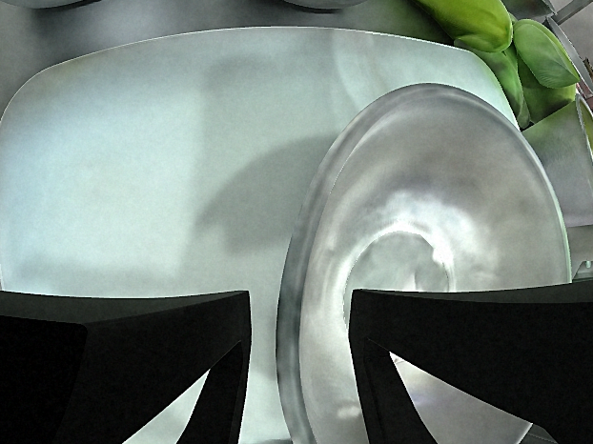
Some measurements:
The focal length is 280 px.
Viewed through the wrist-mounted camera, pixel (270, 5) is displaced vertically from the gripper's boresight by 0.17 meters up.
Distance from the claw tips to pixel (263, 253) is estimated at 0.05 meters.
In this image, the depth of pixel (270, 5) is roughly 0.18 meters.
